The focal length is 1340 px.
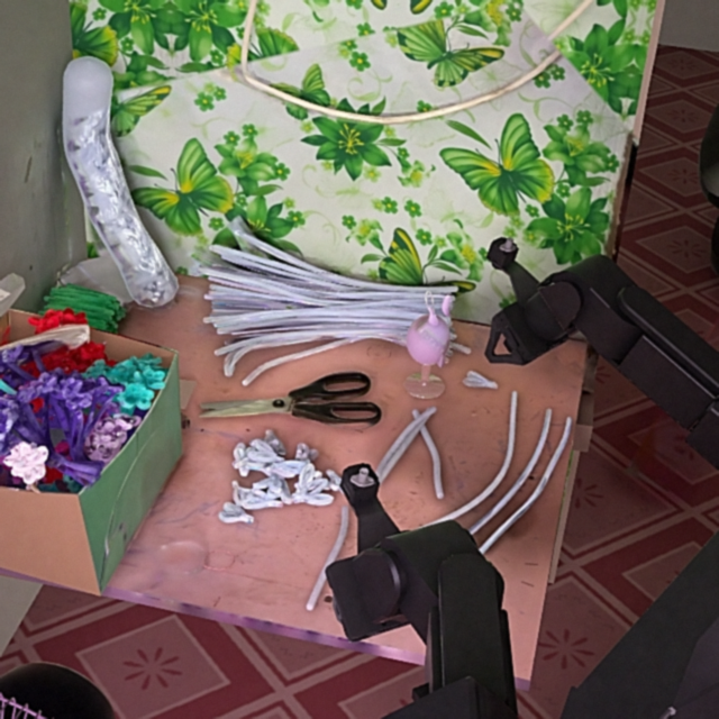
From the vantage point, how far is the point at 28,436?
1.254 m

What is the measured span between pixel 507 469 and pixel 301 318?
1.181 feet

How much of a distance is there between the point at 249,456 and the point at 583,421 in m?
0.419

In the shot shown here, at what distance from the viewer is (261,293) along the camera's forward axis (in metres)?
1.718

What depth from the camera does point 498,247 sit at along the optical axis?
1542 mm

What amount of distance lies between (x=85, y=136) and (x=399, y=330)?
1.493 ft

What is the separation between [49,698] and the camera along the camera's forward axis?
1.138 metres

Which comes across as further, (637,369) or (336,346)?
(336,346)

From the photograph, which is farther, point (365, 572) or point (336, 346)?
point (336, 346)

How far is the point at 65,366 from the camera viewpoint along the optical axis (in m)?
1.401

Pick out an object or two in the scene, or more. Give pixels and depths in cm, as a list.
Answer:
- long white craft stem (263, 337): 167.6 cm
- black handled scissors (221, 408): 157.1 cm
- purple pipe cleaner flowers (10, 413): 123.6 cm

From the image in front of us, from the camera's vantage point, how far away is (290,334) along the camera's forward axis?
168.3cm

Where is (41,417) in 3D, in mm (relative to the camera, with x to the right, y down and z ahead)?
(-310, 56, 1311)

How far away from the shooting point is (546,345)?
1530 mm

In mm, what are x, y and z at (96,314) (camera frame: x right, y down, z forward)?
(-328, -57, 1672)

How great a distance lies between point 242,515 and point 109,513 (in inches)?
6.59

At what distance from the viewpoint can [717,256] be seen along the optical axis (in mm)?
2723

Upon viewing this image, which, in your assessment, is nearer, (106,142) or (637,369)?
(637,369)
